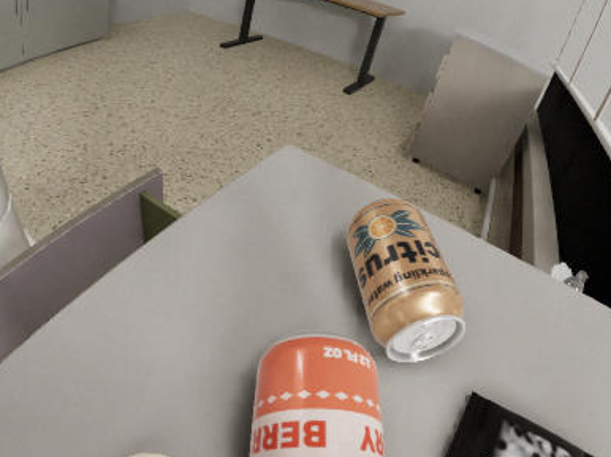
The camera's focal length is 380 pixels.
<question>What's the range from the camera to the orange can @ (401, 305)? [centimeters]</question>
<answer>22.3 centimeters</answer>
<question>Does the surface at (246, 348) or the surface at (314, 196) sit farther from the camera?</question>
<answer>the surface at (314, 196)</answer>
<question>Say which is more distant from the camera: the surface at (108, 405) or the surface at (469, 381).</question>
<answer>the surface at (469, 381)</answer>
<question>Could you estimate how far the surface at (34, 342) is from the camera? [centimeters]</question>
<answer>20.0 centimeters</answer>
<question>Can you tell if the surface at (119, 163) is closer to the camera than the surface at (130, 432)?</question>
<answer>no</answer>
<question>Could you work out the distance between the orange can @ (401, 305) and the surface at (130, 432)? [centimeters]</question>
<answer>17.6 centimeters</answer>
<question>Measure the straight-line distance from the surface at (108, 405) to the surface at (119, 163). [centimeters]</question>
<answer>177.4 centimeters</answer>
